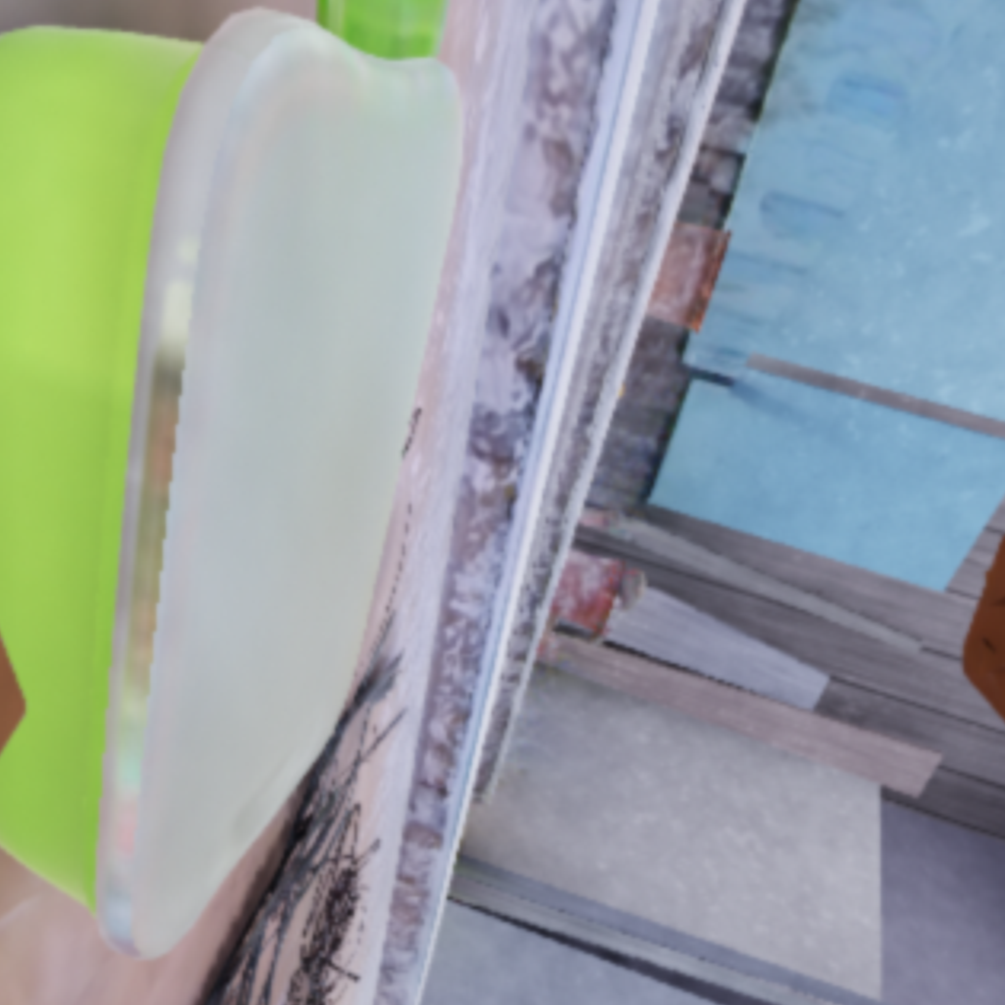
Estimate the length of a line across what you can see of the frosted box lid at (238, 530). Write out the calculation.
True size ≈ 15.8 cm
Edges: (153, 956), (337, 38)
Size in the image = √((337 − 153)² + (956 − 38)²) = 936 px
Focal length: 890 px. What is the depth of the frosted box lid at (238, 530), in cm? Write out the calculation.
Distance from the camera = focal length × true size / size in the image = 890 × 15.8 / 936 = 15.0 cm
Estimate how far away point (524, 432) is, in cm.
57.6
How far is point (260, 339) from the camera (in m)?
0.128
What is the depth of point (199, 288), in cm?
11.3
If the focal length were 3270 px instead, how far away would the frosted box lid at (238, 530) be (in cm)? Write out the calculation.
Distance from the camera = focal length × true size / size in the image = 3270 × 15.8 / 936 = 55.2 cm
